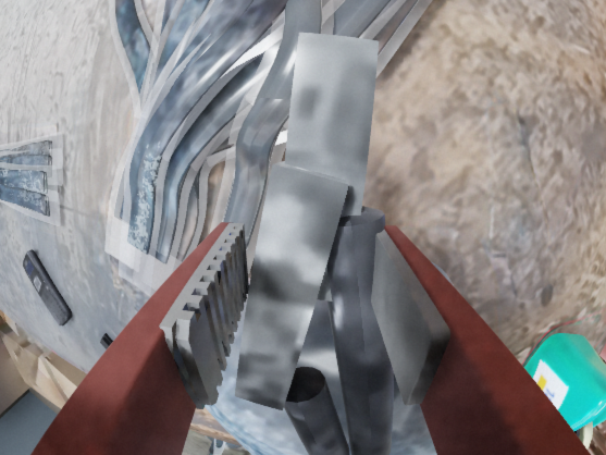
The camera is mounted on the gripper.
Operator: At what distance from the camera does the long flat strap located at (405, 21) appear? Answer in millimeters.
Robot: The estimated depth of the long flat strap located at (405, 21) from the camera is 145 millimeters.
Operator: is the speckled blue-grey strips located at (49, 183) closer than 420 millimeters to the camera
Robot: yes
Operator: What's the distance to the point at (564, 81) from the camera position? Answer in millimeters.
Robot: Measured from the camera, the point at (564, 81) is 145 millimeters away.
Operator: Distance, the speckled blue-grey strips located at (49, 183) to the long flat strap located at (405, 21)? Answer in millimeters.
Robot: Measured in 3D, the distance from the speckled blue-grey strips located at (49, 183) to the long flat strap located at (405, 21) is 381 millimeters.
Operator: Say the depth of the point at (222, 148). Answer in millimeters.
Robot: The point at (222, 148) sits 192 millimeters from the camera.
